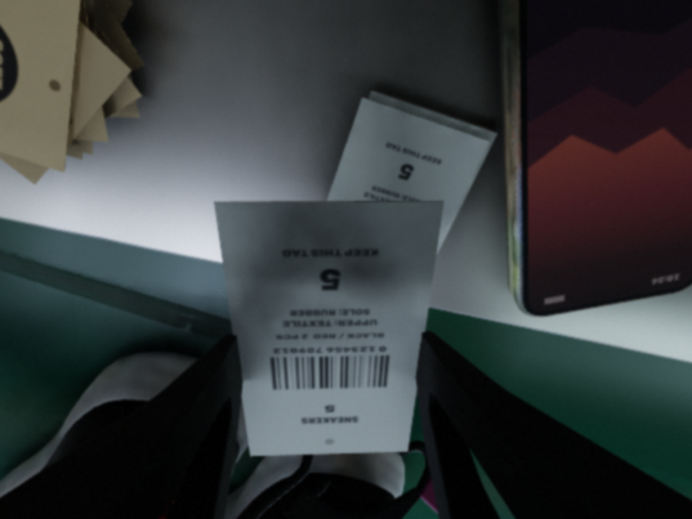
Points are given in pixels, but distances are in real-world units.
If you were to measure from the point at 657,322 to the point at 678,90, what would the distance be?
0.113 meters

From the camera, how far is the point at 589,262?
0.566ft

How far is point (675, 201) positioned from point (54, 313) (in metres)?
0.268

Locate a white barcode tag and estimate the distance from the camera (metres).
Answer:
[326, 330], 0.108 metres

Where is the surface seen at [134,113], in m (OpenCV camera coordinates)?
(-0.068, -0.047, 0.145)

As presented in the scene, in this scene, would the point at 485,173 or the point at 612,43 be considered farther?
the point at 485,173

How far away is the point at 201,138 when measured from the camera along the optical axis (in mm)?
158

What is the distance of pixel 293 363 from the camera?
0.372 feet

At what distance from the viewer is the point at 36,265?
20.4 cm

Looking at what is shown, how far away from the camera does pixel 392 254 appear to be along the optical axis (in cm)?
9.8

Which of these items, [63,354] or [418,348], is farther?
[63,354]

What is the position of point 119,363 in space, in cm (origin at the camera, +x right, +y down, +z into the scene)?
(-11.2, 5.2, 22.4)

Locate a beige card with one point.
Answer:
[88,94]

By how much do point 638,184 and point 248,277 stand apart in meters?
0.138

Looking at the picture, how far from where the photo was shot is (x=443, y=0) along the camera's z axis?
139mm

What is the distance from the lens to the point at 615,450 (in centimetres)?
28.9

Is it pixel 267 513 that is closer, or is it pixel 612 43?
pixel 612 43

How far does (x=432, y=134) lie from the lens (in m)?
0.153

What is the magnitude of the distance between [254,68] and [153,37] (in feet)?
0.104
